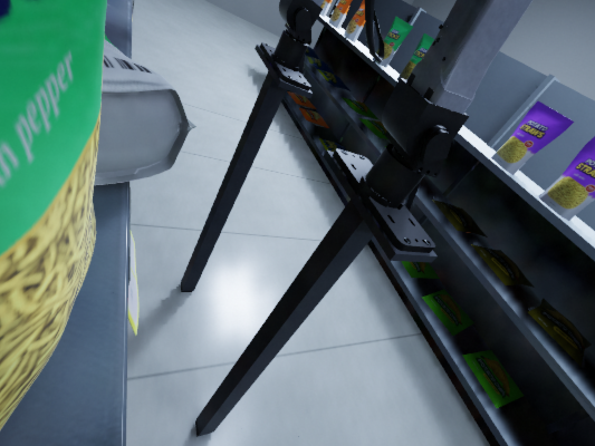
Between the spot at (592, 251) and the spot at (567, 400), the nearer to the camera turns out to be the spot at (592, 251).
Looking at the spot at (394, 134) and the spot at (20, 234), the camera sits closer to the spot at (20, 234).
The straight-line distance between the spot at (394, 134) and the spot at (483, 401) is 1.426 meters.
